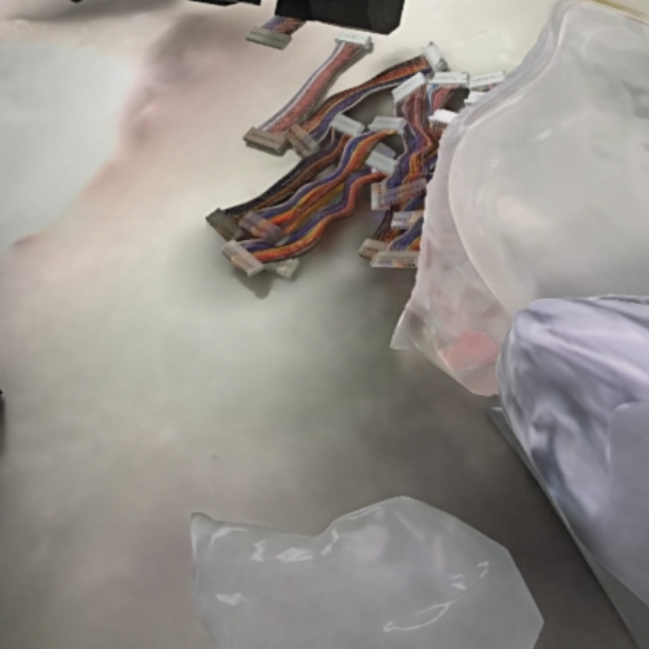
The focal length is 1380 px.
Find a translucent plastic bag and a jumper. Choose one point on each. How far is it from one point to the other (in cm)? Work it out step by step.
Translucent plastic bag: at (365, 634), depth ≈ 56.5 cm
Jumper: at (388, 79), depth ≈ 80.5 cm
Difference in the image plane ≈ 24.2 cm
Depth difference = 80.5 − 56.5 = 24.0 cm
Total distance = √(difference in the image plane² + depth difference²) = √(24.2² + 24.0²) = 34.1 cm
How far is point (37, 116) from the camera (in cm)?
85.8
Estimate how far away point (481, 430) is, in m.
0.634
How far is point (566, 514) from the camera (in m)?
0.567
